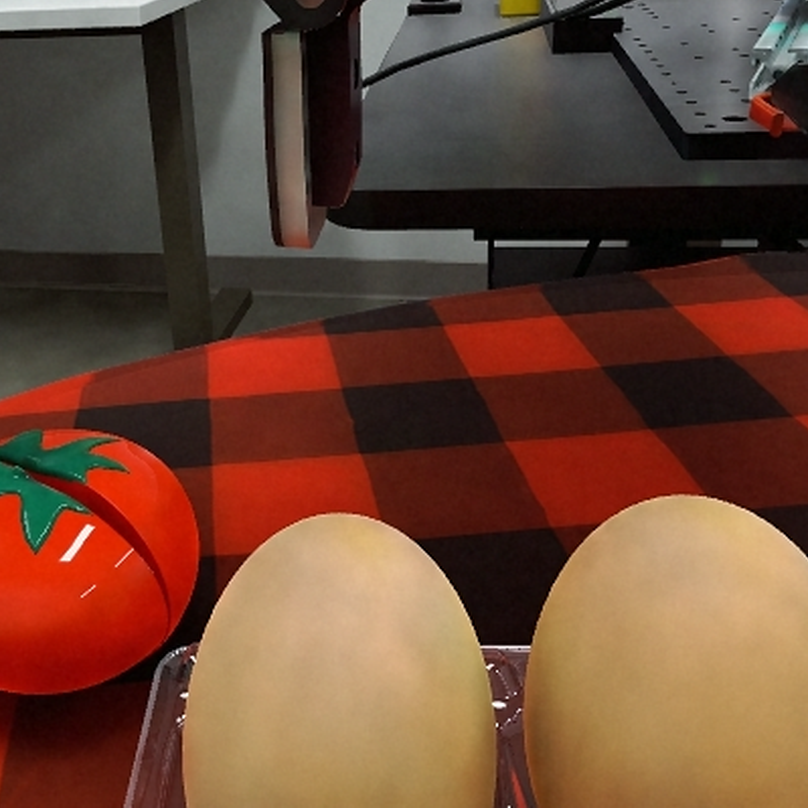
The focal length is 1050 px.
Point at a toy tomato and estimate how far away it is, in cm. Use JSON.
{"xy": [25, 566], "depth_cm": 18.4}
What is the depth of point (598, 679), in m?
0.128
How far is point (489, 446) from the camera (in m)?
0.285
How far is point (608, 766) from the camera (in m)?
0.126
